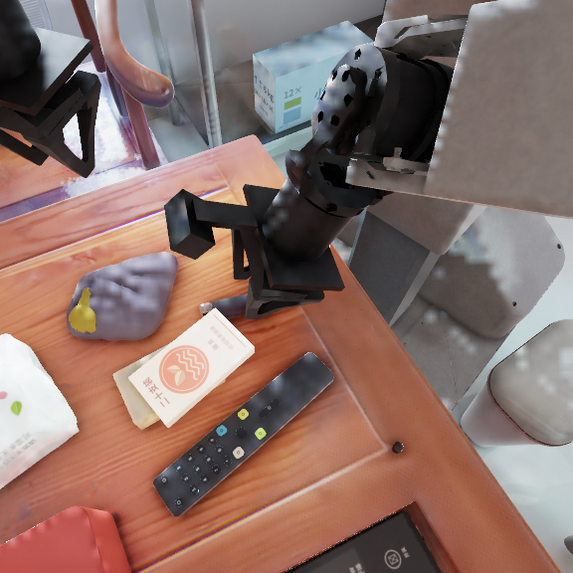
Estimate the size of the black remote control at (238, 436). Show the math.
Physical size ≈ 17.8 cm
Edge pixels: (163, 501), (324, 363)
Size in pixels = sqrt((324 - 163)^2 + (501 - 363)^2) = 212 px
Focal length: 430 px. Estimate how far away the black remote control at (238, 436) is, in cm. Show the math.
Distance = focal length * physical size / size in pixels = 430 * 17.8 / 212 = 36.1 cm
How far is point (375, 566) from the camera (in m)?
0.351
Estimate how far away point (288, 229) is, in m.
0.319
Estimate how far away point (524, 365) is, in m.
0.817
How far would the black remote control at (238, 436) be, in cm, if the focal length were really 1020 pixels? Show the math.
Distance = focal length * physical size / size in pixels = 1020 * 17.8 / 212 = 85.6 cm
